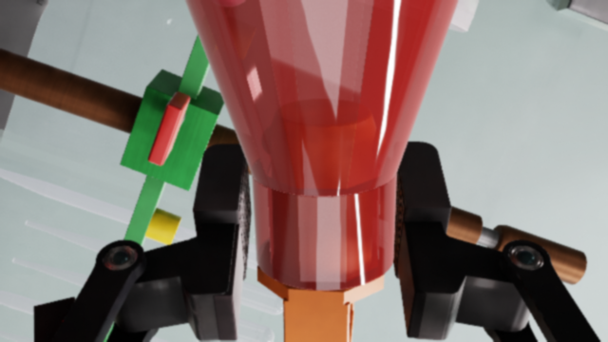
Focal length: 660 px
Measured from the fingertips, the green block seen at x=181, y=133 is 14.6 cm away.
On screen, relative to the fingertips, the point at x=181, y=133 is higher.
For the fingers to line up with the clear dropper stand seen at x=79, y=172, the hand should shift 12.6 cm to the left.
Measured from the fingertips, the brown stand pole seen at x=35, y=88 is 17.8 cm away.
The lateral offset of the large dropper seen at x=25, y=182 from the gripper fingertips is 16.1 cm to the left.
